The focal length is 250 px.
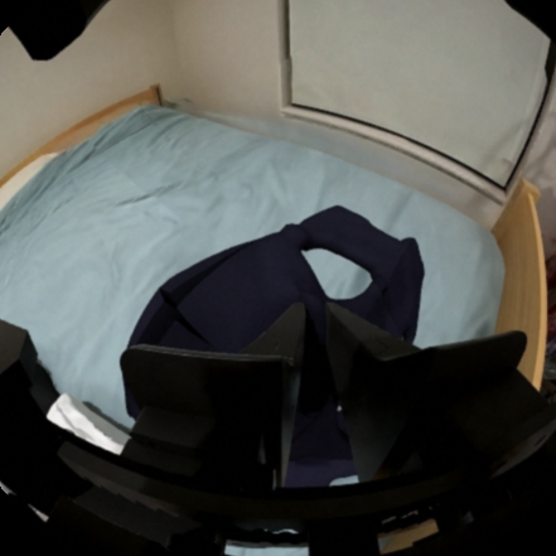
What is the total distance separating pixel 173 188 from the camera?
658 mm

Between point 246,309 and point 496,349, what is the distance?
102mm

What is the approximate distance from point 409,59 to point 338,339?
3.926 feet

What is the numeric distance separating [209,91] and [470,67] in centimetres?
165.3

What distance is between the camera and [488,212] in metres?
0.79

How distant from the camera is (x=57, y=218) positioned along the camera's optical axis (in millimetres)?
631

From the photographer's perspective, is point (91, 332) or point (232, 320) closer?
point (232, 320)

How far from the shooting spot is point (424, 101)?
2.407ft

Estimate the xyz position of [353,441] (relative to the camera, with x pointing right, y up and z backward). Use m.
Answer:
(0.024, -0.053, -0.064)

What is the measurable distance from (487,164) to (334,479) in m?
1.22

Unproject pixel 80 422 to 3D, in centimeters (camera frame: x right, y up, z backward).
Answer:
(-27.5, -21.0, -22.5)

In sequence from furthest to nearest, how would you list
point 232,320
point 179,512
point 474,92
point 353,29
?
point 353,29 > point 474,92 > point 232,320 > point 179,512

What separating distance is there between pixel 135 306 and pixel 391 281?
1.528 ft

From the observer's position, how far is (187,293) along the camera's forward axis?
0.12m

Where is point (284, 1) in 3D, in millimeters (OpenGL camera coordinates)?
(33, 1347, -652)

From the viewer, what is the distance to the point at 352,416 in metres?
0.07

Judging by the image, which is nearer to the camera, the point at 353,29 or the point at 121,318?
the point at 121,318

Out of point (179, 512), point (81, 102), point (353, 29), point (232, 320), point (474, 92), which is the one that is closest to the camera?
point (179, 512)

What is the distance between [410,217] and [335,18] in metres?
1.03

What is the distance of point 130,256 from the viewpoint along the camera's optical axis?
1.696 ft

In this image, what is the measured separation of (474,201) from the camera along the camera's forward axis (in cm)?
80.9

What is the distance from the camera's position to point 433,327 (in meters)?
0.37

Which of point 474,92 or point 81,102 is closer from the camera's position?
point 474,92
